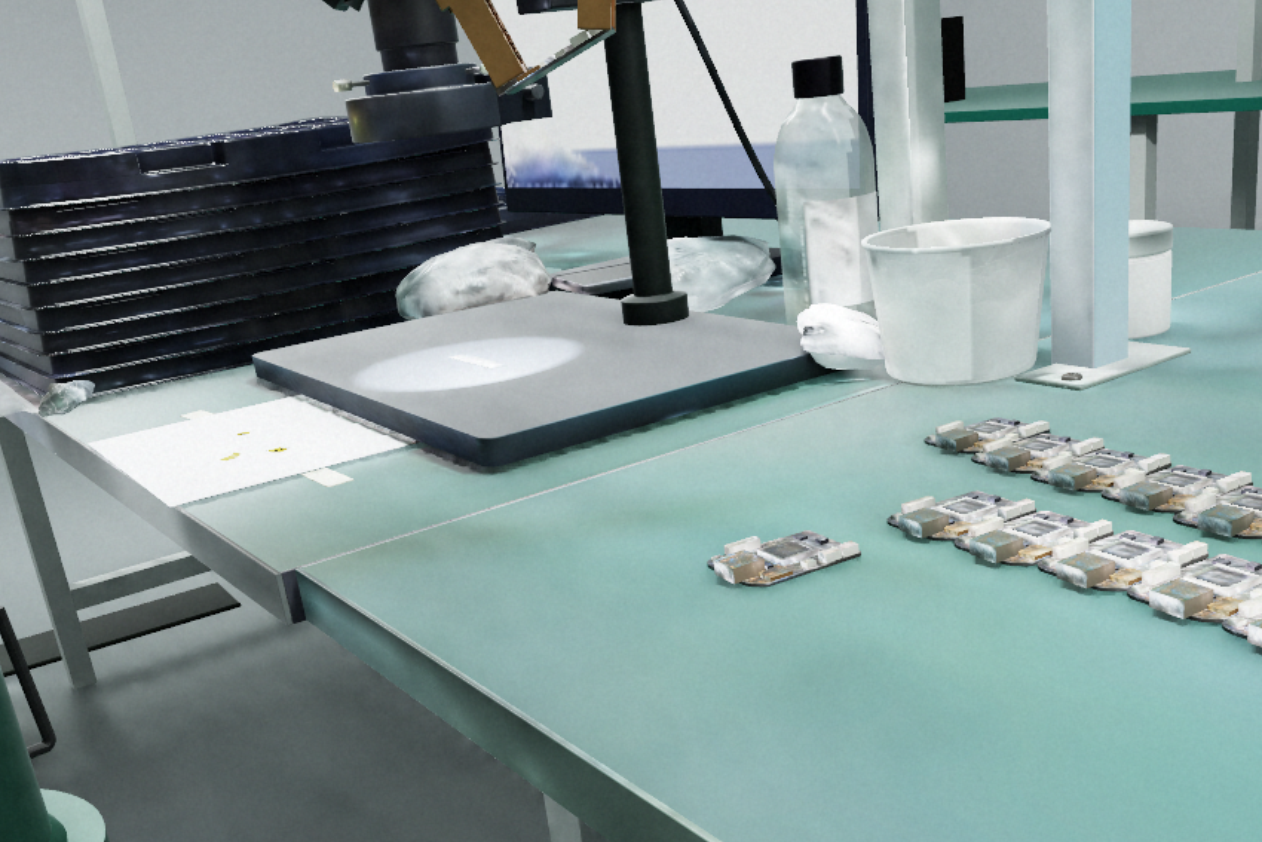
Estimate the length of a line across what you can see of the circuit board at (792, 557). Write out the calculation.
True span ~ 6.0 cm
Edge pixels: (708, 567), (857, 550)
Apparent span = sqrt((857 - 708)**2 + (567 - 550)**2) = 150 px
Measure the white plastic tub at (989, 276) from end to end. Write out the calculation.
True span ~ 9.4 cm
Edge pixels: (876, 310), (1043, 293)
Apparent span = sqrt((1043 - 876)**2 + (310 - 293)**2) = 168 px
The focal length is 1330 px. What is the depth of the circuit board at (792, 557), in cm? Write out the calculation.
Distance from the camera = focal length * true span / apparent span = 1330 * 6.0 / 150 = 53.2 cm
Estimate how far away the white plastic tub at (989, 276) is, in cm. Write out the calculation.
Distance from the camera = focal length * true span / apparent span = 1330 * 9.4 / 168 = 74.4 cm
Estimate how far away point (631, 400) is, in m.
0.740
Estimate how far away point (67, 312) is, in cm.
97.6
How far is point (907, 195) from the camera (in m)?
0.824
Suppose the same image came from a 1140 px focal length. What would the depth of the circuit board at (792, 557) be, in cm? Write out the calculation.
Distance from the camera = focal length * true span / apparent span = 1140 * 6.0 / 150 = 45.6 cm
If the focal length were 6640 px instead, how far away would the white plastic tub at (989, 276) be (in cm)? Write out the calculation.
Distance from the camera = focal length * true span / apparent span = 6640 * 9.4 / 168 = 371.5 cm
